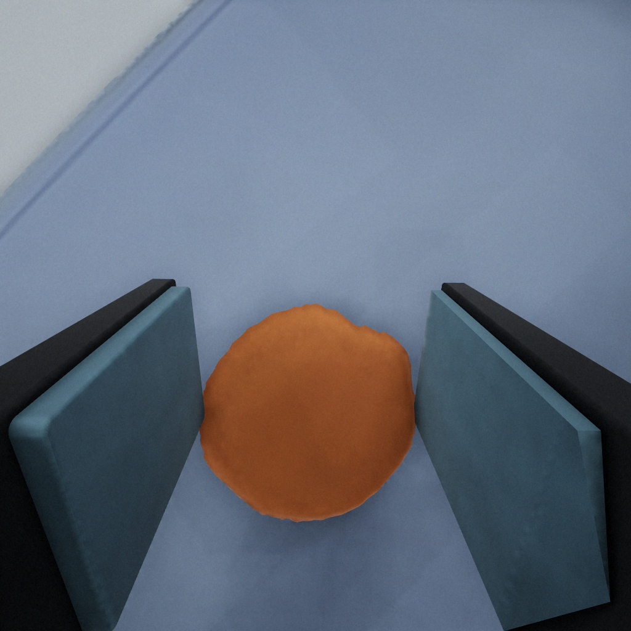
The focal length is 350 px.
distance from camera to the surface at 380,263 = 4.6 inches
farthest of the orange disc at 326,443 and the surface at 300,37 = The surface at 300,37
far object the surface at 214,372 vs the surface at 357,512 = The surface at 357,512
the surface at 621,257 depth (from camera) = 4.6 inches
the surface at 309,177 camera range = 4.7 inches
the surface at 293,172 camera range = 4.7 inches
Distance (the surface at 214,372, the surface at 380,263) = 2.6 inches
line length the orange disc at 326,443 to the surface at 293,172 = 3.5 inches
